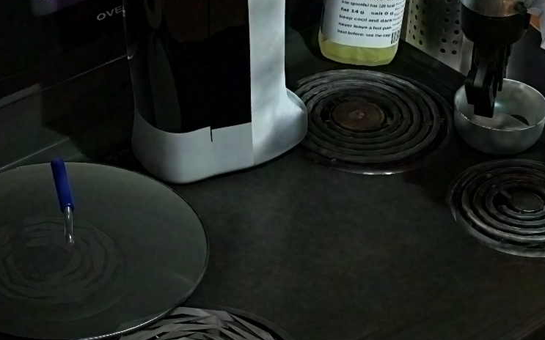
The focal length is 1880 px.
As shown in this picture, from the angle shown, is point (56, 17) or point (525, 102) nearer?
point (56, 17)

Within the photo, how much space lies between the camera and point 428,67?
91.12 inches

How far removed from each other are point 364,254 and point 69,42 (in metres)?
0.40

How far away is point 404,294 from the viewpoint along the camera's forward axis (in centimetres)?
195.7

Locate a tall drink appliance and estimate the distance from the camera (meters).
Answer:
(194, 30), 1.992 meters

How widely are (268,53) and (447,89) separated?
321 mm

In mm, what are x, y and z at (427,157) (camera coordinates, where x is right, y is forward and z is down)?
(178, 2155, -14)

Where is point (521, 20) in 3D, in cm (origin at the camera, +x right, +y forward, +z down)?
(26.0, 196.6, -15.7)

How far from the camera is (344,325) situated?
1913mm

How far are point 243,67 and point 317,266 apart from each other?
23.3 centimetres

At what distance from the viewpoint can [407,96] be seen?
2.24 metres

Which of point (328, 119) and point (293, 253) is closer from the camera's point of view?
point (293, 253)

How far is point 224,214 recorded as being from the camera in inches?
80.91

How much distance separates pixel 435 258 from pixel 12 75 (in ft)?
1.67

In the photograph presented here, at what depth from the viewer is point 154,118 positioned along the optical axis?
2.06 metres

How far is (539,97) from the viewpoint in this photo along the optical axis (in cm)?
220.4

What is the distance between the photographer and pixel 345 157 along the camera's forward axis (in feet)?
7.00
